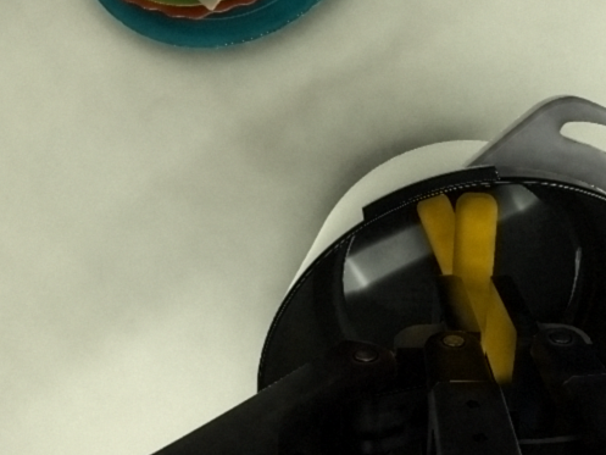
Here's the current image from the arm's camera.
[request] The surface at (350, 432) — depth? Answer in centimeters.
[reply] approximately 12.0 cm
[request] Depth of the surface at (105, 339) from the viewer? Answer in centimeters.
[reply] approximately 23.9 cm
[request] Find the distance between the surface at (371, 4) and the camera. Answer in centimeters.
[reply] approximately 19.4 cm
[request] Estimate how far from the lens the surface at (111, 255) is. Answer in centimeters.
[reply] approximately 22.9 cm
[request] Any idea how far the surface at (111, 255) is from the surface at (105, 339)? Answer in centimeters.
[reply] approximately 3.7 cm
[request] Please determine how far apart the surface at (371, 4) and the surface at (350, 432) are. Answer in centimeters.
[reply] approximately 13.8 cm
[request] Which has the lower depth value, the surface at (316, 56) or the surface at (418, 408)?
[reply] the surface at (418, 408)
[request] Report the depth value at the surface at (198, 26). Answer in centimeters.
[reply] approximately 19.3 cm
